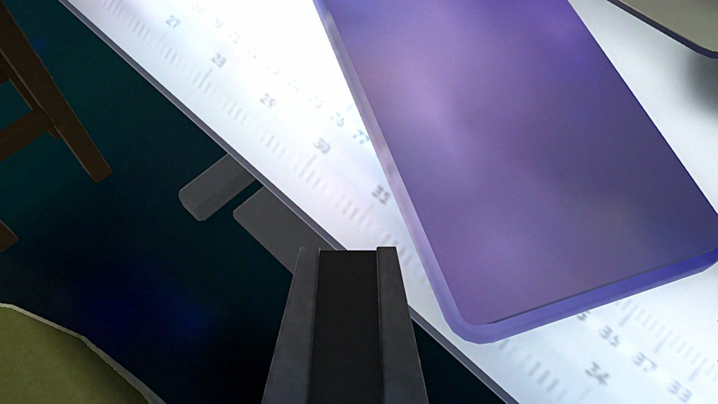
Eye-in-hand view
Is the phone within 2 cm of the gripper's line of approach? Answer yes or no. No.
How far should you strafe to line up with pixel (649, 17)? The left/right displacement of pixel (649, 17) relative to the tool tip is 10.0 cm right.
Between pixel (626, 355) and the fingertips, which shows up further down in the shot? In the shot, pixel (626, 355) appears further down.
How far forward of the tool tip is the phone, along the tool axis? Looking down the gripper's axis, the fingertips are behind the phone by 3.1 cm.
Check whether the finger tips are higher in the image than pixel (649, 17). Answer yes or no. No.
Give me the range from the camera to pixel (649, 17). The range from the camera to pixel (649, 17) is 20.9 cm.
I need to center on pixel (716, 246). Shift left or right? The side of the gripper that pixel (716, 246) is on is the right.
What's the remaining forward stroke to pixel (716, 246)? Depth-wise, along the approach, pixel (716, 246) lies in front of the fingers by 0.8 cm.
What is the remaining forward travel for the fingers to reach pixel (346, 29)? Along the gripper's pointing direction, pixel (346, 29) lies ahead of the fingertips by 7.6 cm.
